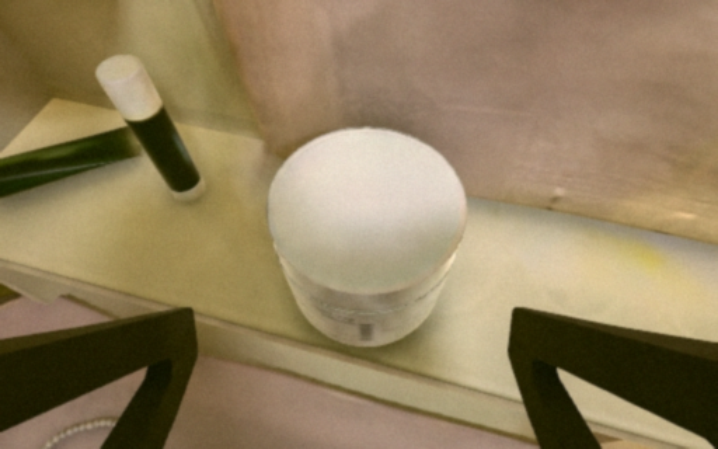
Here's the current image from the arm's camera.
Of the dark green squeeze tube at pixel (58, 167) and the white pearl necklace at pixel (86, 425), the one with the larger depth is the white pearl necklace.
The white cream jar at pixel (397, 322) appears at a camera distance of 14cm.
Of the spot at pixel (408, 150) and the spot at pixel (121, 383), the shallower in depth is the spot at pixel (408, 150).
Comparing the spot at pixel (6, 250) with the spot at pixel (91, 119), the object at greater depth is the spot at pixel (91, 119).
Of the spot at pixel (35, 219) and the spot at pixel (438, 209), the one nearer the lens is the spot at pixel (438, 209).
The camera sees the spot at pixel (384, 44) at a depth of 13cm.
